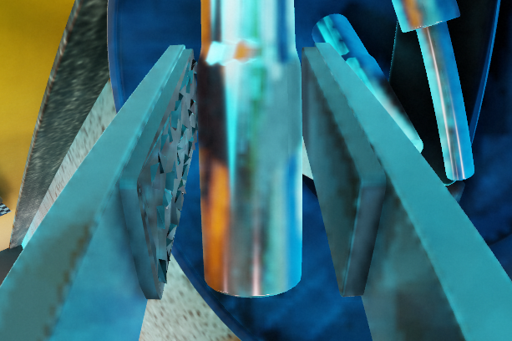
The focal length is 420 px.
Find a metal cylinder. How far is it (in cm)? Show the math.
Location: (243, 94)
Endpoints: (197, 104), (301, 102)
Apparent size = √((301 − 197)² + (104 − 102)²) = 104 px
Physical size ≈ 2.2 cm
Distance = focal length × physical size / apparent size = 420 × 2.2 / 104 = 8.9 cm
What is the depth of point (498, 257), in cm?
15.6
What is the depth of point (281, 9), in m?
0.084
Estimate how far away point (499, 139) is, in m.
0.161
